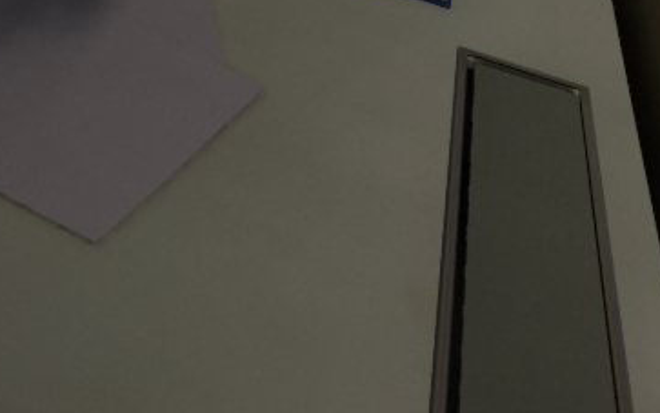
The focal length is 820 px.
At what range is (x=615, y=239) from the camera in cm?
65.0

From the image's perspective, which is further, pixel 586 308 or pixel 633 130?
pixel 633 130

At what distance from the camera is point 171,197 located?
56.9 cm

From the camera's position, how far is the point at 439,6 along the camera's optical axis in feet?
2.795

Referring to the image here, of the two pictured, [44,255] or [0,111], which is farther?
[0,111]

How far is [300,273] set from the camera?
0.546 metres

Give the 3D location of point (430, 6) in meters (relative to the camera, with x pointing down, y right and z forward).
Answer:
(-0.207, 0.104, 0.847)

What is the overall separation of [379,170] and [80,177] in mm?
217

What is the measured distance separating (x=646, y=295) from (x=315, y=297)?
263 millimetres

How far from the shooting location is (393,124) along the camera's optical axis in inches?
27.06

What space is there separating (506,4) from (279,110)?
1.174 feet

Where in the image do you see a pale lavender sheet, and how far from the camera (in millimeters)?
(106, 139), 591 millimeters

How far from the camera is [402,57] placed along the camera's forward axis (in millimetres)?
765

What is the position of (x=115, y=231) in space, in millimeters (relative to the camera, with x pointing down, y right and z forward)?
(16, -135, 536)

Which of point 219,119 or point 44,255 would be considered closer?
point 44,255

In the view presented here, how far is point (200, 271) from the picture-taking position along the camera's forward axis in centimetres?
52.8

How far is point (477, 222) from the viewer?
0.622 m

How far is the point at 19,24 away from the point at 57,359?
1.006ft
